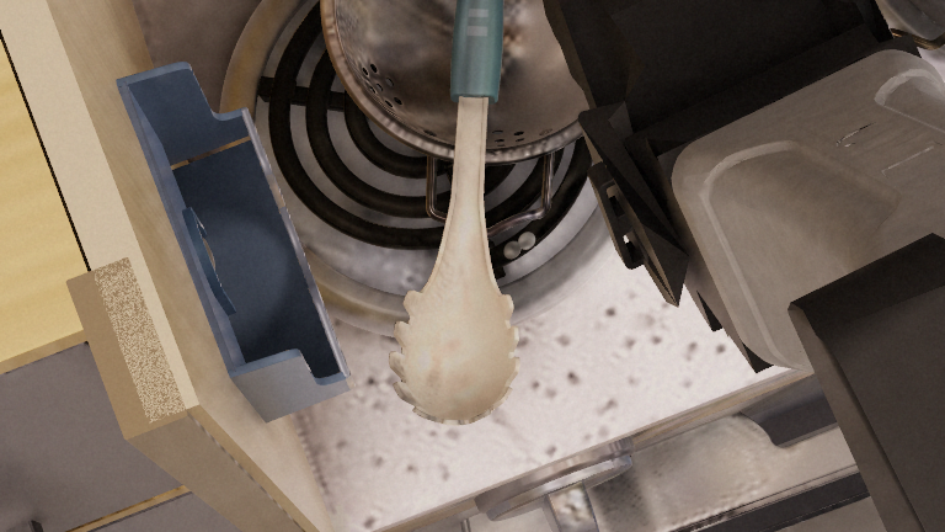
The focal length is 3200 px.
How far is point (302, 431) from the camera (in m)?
0.988
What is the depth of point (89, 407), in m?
0.623
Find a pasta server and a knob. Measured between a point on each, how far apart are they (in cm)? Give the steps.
Pasta server: pixel (463, 320), depth ≈ 93.4 cm
Knob: pixel (561, 514), depth ≈ 102.1 cm
Difference in the image plane ≈ 7.1 cm
Depth difference = 102.1 − 93.4 = 8.7 cm
Distance = √(difference in the image plane² + depth difference²) = √(7.1² + 8.7²) = 11.2 cm
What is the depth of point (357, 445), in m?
0.987
